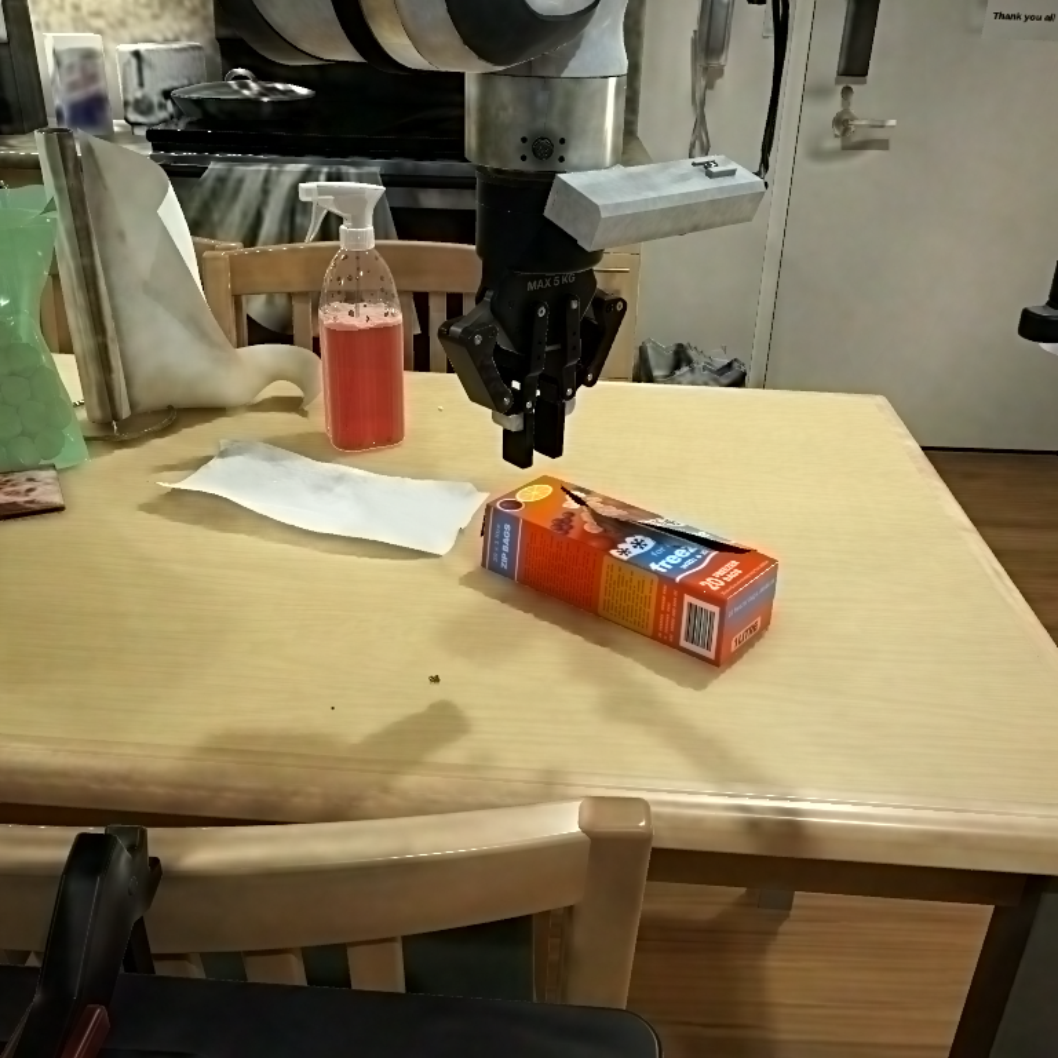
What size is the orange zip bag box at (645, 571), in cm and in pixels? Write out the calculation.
Real size ≈ 22.9 cm
Opposite edges: (486, 508), (769, 621)
Apparent size = √((769 - 486)² + (621 - 508)²) = 305 px
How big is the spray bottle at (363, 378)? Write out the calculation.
Real size ≈ 19.0 cm
Opposite edges: (356, 250), (367, 450)
Apparent size = √((367 - 356)² + (450 - 250)²) = 200 px
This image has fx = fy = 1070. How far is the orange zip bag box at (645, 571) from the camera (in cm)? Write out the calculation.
Depth = focal length × real size / apparent size = 1070 × 22.9 / 305 = 80.3 cm
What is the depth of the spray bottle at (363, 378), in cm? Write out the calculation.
Depth = focal length × real size / apparent size = 1070 × 19.0 / 200 = 101.7 cm
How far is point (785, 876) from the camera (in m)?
0.685
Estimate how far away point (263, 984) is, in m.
0.388
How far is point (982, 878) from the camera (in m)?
0.675
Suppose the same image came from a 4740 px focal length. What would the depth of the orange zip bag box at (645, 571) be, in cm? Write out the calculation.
Depth = focal length × real size / apparent size = 4740 × 22.9 / 305 = 355.9 cm
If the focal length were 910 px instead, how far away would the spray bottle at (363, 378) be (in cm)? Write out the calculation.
Depth = focal length × real size / apparent size = 910 × 19.0 / 200 = 86.5 cm
